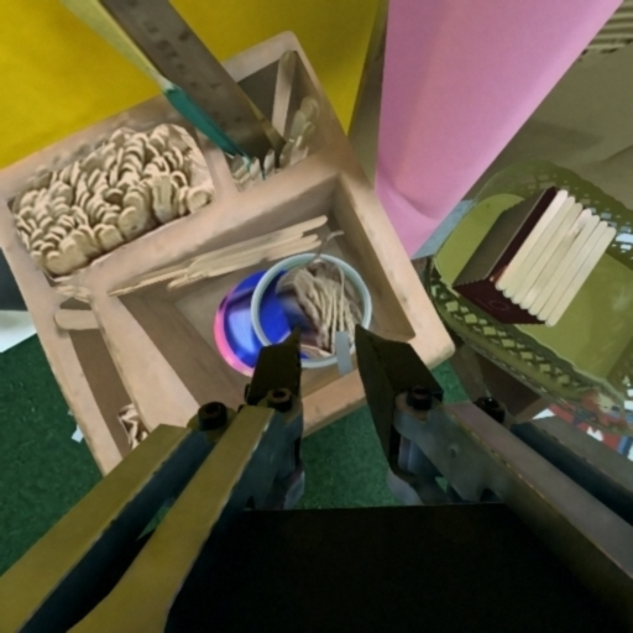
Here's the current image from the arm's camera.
From the tape roll at pixel column 296, row 259 to the wooden sticks at pixel column 214, row 262 it is 6 centimeters.
Comparing how far the spot at column 369, row 163 and the tape roll at pixel column 296, row 259 are from the camera, the farther is the spot at column 369, row 163.
The estimated depth of the stick-covered red box at pixel column 523, row 281 from the camera is 28 centimeters.
The camera sees the spot at column 422, row 21 at a depth of 8 centimeters.
